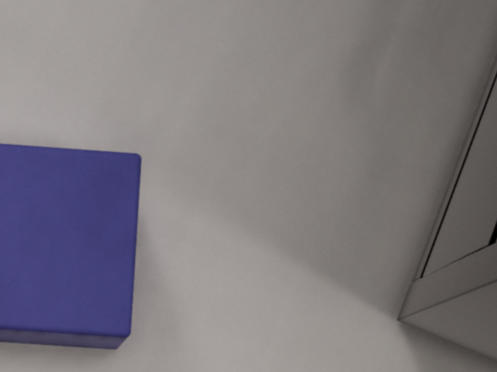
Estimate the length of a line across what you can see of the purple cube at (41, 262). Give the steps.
Actual size ≈ 6.8 cm
Edge pixels: (36, 344), (49, 147)
Size in pixels = sqrt((49 - 36)^2 + (344 - 147)^2) = 197 px
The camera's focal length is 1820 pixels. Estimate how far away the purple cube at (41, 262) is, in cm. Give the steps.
Distance = focal length * actual size / size in pixels = 1820 * 6.8 / 197 = 62.8 cm
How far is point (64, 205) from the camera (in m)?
0.586
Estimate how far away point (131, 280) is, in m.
0.583
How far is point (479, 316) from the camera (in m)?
0.576
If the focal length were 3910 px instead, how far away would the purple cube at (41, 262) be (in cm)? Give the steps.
Distance = focal length * actual size / size in pixels = 3910 * 6.8 / 197 = 135.0 cm
